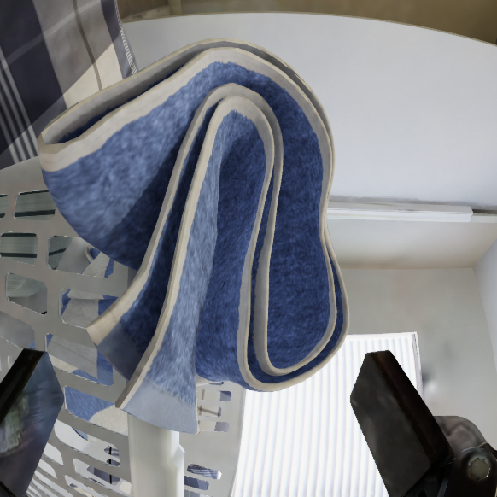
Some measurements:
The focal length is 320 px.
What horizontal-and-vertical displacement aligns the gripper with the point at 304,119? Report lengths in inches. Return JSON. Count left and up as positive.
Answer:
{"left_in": -1.9, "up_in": 2.6}
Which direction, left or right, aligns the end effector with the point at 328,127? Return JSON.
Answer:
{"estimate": "right"}
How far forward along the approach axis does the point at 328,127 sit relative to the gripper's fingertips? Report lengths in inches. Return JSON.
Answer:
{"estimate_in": 3.0}
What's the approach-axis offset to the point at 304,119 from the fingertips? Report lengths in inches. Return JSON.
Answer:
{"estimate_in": 3.4}
